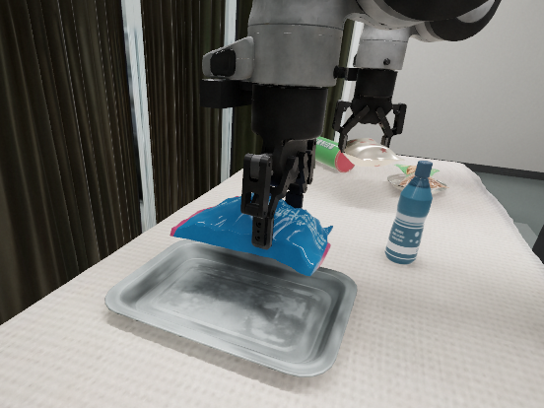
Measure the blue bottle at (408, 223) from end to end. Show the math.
Physical size: about 13.1 cm
Edges: (398, 263), (421, 178)
Apparent size = sqrt((421 - 398)^2 + (263 - 178)^2) = 88 px
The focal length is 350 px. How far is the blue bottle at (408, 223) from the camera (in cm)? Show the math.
Distance = focal length * physical size / apparent size = 350 * 13.1 / 88 = 52.1 cm
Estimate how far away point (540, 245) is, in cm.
86.4
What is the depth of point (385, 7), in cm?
24.1
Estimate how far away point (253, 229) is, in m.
0.37
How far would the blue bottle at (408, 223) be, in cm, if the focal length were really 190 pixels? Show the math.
Distance = focal length * physical size / apparent size = 190 * 13.1 / 88 = 28.3 cm
